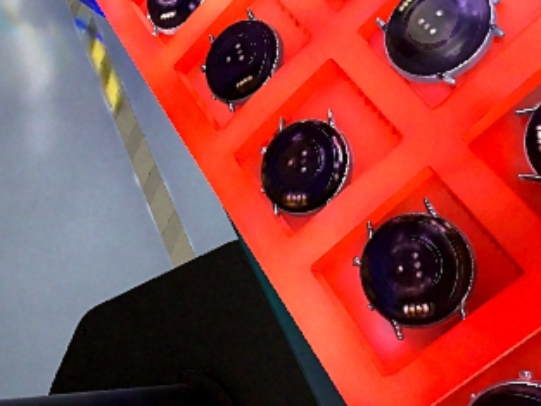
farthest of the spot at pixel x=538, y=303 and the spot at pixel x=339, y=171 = The spot at pixel x=339, y=171
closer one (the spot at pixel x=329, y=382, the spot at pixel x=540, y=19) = The spot at pixel x=540, y=19
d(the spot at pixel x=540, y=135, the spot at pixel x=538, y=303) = 57 mm
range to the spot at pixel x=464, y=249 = 196 mm
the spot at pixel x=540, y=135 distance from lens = 189 mm
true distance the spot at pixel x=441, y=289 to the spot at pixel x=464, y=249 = 16 mm
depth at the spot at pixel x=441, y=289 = 194 mm
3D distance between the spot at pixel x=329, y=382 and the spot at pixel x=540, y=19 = 162 mm
